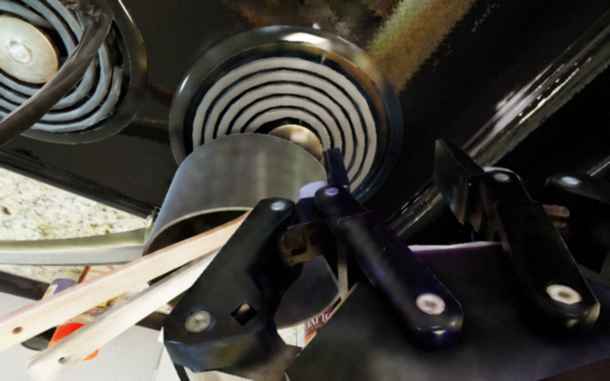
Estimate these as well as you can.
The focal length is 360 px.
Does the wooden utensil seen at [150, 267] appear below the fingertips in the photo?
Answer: Yes.
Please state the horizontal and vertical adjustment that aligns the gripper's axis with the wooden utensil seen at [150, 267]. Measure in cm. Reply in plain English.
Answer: Move 15.8 cm to the left and 12.0 cm down to align with the wooden utensil seen at [150, 267].
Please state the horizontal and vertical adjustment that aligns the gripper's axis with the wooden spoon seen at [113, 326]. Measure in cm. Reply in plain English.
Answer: Move 19.4 cm to the left and 17.1 cm down to align with the wooden spoon seen at [113, 326].
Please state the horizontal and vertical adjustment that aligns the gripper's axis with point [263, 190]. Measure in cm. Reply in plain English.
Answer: Move 6.8 cm to the left and 6.3 cm down to align with point [263, 190].
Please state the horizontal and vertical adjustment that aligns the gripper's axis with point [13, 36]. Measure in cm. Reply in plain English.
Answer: Move 26.3 cm to the left and 4.0 cm up to align with point [13, 36].
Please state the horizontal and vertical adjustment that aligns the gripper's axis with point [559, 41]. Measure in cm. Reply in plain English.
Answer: Move 18.8 cm to the right and 3.2 cm up to align with point [559, 41].
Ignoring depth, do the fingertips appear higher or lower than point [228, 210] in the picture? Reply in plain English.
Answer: The fingertips are higher in the picture.
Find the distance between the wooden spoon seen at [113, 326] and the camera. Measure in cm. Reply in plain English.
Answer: Roughly 29.4 cm.
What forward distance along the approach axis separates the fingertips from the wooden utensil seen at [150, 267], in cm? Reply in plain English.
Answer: Something like 6.8 cm.
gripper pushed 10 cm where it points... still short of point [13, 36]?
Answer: Yes.
